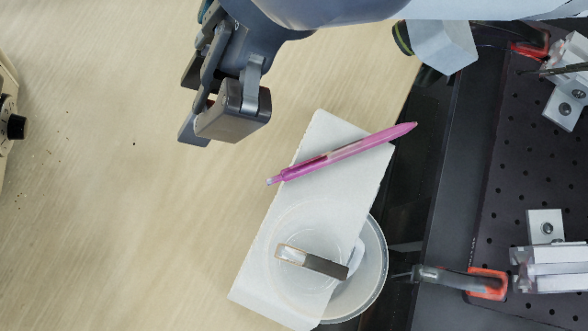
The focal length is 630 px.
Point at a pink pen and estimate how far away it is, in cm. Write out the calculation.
Position in the image: (288, 171)
Edges: (266, 182), (417, 123)
Size in the image = √((417 - 266)² + (182 - 123)²) = 162 px
Actual size ≈ 14.2 cm
Depth = focal length · actual size / size in the image = 630 · 14.2 / 162 = 55.2 cm
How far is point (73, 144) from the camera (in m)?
0.555
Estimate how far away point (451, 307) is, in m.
0.601
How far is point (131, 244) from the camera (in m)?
0.550
